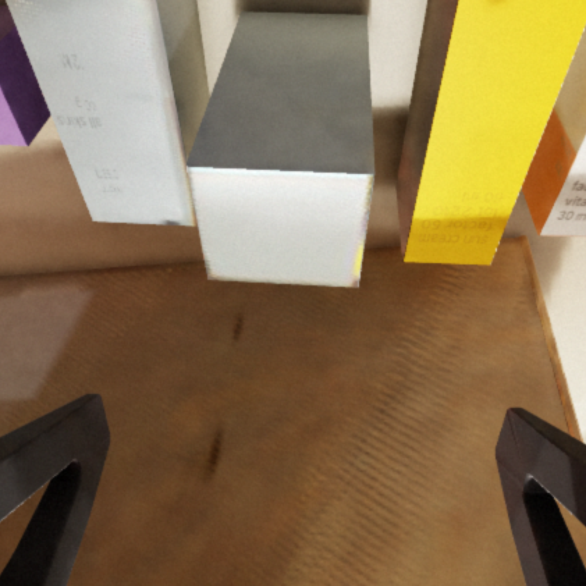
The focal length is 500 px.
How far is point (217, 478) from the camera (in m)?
0.23
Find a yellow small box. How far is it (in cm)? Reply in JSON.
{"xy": [482, 53], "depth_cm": 16.2}
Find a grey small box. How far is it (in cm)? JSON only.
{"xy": [290, 132], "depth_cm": 15.1}
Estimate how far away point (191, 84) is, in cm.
20.7
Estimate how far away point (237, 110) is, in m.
0.16
